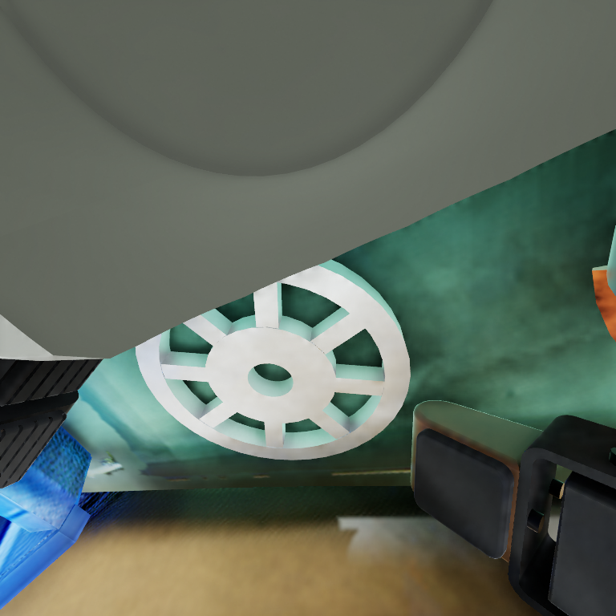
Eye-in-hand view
What depth does the camera see the white spoked disc near x=234, y=361 at?
Answer:
Approximately 0.082m.
Estimate the camera's range to the point at x=66, y=595.
Answer:
Depth: 0.100m.
Need depth of the point at x=497, y=427 from the camera.
Answer:
Estimated at 0.076m.
Is the point at x=54, y=389 more in the foreground than the point at x=373, y=573?
Answer:
yes
